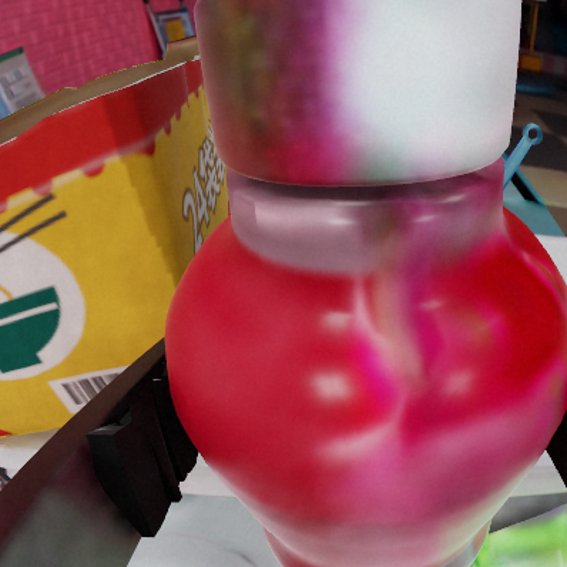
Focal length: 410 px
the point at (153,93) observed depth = 13.4 cm
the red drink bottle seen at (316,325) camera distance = 4.2 cm
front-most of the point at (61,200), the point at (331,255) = the point at (331,255)
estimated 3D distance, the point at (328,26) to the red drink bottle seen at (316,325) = 2.9 cm
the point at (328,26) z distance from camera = 2.8 cm
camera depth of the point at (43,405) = 19.0 cm
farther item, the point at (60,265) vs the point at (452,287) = the point at (60,265)
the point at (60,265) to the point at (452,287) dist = 15.2 cm
